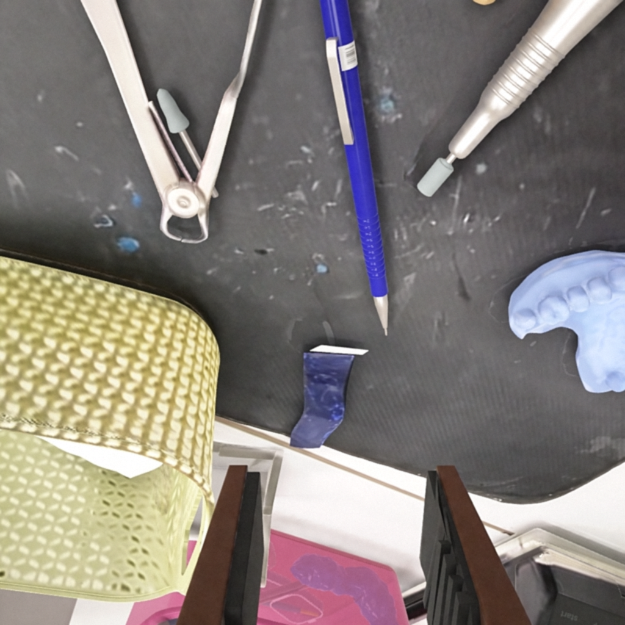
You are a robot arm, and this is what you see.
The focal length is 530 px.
deeper of the surface at (113, 134) and the rotary handpiece at (536, 58) - The surface at (113, 134).
deeper of the blue articulating paper strip at (322, 388) and the grey mounted bur at (438, 173) - The blue articulating paper strip.
deeper of the steel caliper at (154, 146) and the surface at (608, 365) - The surface at (608, 365).
deeper of the surface at (536, 312) and the surface at (3, 481) - The surface at (3, 481).
farther-by the surface at (339, 228) vs the surface at (384, 83) - 3.5 centimeters.
Euclidean distance the steel caliper at (154, 146) to the grey mounted bur at (438, 173) - 9.4 centimeters.
